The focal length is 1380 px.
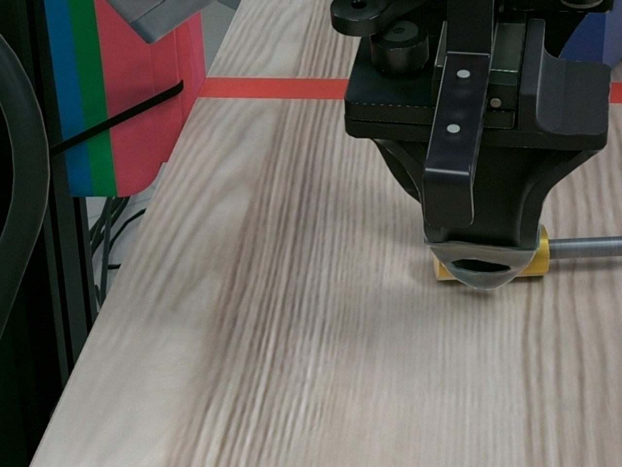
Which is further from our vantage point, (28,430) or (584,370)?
(28,430)

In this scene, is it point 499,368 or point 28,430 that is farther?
point 28,430

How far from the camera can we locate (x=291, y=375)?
0.366m

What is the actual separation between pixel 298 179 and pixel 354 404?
0.428 feet

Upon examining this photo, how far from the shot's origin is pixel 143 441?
343 mm

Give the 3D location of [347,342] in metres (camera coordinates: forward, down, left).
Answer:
(0.379, 0.030, -0.010)

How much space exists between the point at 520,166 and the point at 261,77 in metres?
0.222

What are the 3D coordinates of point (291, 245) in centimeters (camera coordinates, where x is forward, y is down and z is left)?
(42.7, 0.4, 0.6)

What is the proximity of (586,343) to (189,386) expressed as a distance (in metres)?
0.108

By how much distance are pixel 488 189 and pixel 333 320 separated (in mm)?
64

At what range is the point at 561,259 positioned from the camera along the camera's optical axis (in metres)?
0.415

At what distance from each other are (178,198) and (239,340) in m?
0.090

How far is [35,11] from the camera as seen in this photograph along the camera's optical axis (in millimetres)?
528

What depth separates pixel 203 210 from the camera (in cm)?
44.9

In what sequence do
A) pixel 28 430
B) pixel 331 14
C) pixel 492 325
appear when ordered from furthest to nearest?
1. pixel 28 430
2. pixel 492 325
3. pixel 331 14

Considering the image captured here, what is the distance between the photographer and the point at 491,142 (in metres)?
0.321

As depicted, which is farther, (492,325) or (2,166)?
(2,166)

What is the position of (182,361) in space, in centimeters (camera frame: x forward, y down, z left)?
(37.3, 3.4, 3.5)

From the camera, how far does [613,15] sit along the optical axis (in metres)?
0.531

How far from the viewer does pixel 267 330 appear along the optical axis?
1.265 feet

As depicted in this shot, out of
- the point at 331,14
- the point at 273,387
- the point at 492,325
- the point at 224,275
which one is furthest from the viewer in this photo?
the point at 224,275

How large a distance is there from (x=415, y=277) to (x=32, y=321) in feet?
0.715

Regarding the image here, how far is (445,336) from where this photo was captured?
380mm
